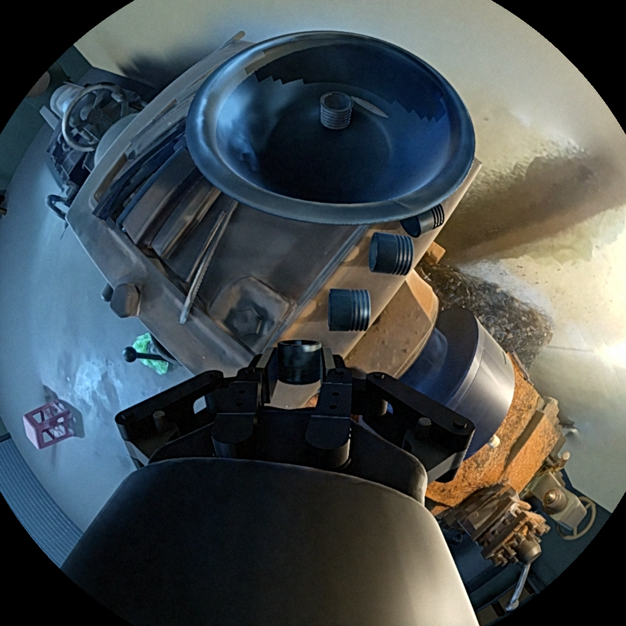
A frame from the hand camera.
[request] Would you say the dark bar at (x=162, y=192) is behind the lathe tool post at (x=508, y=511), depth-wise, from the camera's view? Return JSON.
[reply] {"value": false}
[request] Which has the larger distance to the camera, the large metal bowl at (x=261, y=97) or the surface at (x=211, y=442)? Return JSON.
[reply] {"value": "large metal bowl at (x=261, y=97)"}
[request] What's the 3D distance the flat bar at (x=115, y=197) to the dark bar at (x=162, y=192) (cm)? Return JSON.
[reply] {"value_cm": 7.3}
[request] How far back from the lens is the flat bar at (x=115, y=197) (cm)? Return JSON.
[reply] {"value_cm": 16.8}
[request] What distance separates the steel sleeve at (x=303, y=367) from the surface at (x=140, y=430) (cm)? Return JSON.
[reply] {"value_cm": 9.9}
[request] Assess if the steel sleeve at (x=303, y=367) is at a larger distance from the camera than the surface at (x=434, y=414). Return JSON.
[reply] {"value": true}
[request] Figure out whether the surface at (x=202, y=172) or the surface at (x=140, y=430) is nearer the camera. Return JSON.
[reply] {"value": "surface at (x=140, y=430)"}
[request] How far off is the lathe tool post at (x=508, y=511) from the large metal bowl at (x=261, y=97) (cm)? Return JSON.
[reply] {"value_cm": 85.5}
